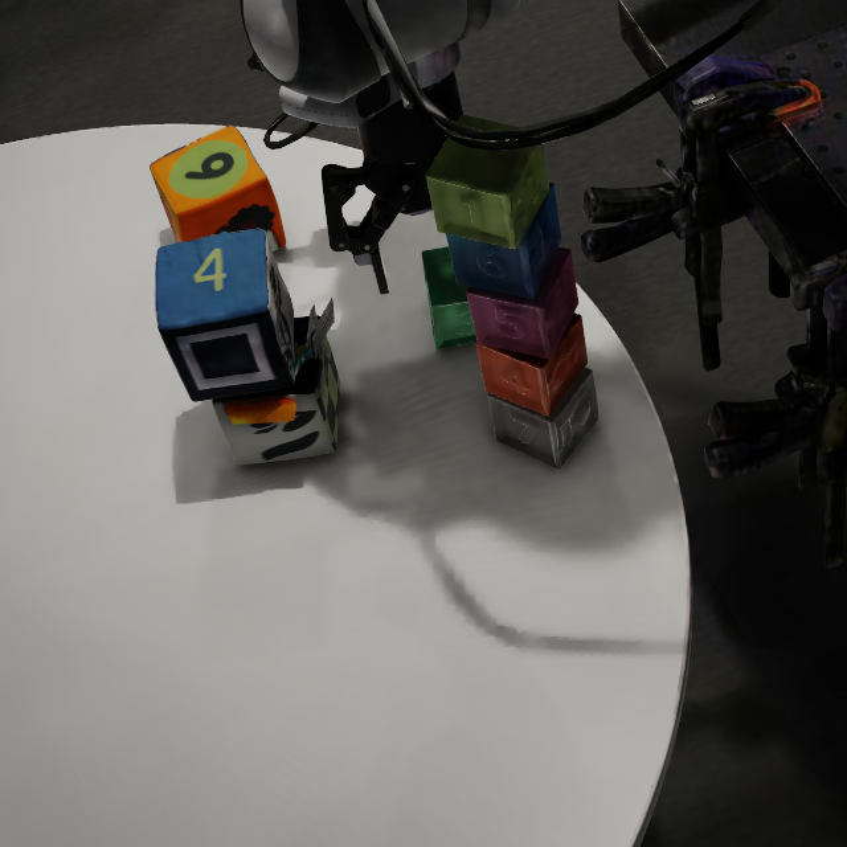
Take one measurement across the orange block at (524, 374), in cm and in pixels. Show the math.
Real span ≈ 7.3 cm
Edges: (484, 386), (587, 357)
Span in the image = √((587 − 484)² + (386 − 357)²) = 107 px
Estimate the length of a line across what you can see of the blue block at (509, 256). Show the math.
Real span ≈ 7.4 cm
Edges: (457, 283), (560, 231)
Span in the image = √((560 − 457)² + (283 − 231)²) = 115 px
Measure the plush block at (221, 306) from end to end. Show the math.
Real span ≈ 11.2 cm
Edges: (194, 239), (257, 391)
Span in the image = √((257 − 194)² + (391 − 239)²) = 165 px
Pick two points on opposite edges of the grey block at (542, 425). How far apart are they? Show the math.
Real span ≈ 7.5 cm
Edges: (496, 438), (598, 411)
Span in the image = √((598 − 496)² + (438 − 411)²) = 106 px
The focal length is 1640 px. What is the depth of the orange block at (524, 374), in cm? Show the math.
Depth = focal length × real span ÷ span in the image = 1640 × 7.3 ÷ 107 = 111.9 cm
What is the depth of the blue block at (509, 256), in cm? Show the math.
Depth = focal length × real span ÷ span in the image = 1640 × 7.4 ÷ 115 = 105.5 cm
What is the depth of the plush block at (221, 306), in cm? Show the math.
Depth = focal length × real span ÷ span in the image = 1640 × 11.2 ÷ 165 = 111.3 cm
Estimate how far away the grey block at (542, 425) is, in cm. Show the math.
Depth = focal length × real span ÷ span in the image = 1640 × 7.5 ÷ 106 = 116.0 cm
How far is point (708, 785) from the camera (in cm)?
176.7
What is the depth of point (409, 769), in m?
1.025
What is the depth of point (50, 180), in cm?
144.2
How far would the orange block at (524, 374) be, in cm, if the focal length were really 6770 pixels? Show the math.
Depth = focal length × real span ÷ span in the image = 6770 × 7.3 ÷ 107 = 461.9 cm
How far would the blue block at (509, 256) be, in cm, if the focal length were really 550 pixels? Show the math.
Depth = focal length × real span ÷ span in the image = 550 × 7.4 ÷ 115 = 35.4 cm
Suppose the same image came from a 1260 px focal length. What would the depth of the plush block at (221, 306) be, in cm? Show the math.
Depth = focal length × real span ÷ span in the image = 1260 × 11.2 ÷ 165 = 85.5 cm
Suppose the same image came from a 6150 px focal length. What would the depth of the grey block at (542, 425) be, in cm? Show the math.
Depth = focal length × real span ÷ span in the image = 6150 × 7.5 ÷ 106 = 435.1 cm
